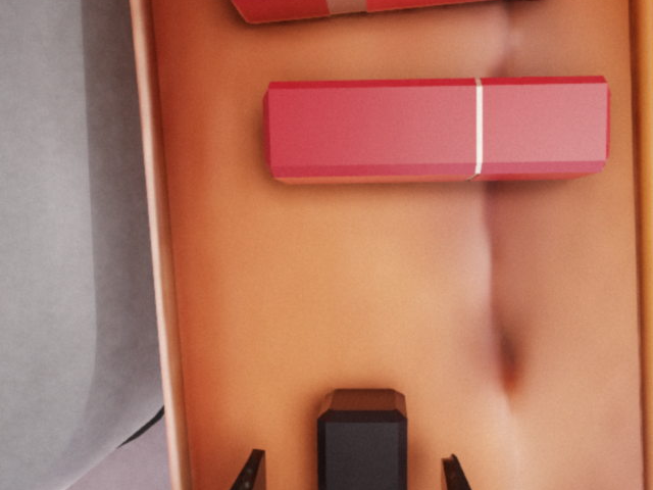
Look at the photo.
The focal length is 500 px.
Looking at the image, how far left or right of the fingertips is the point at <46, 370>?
Left by 21.3 cm
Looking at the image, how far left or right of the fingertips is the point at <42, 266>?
Left by 21.0 cm
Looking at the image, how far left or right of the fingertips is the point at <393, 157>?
Right by 0.9 cm
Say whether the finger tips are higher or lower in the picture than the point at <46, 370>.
Lower
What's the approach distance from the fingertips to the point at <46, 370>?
Approximately 15.7 cm
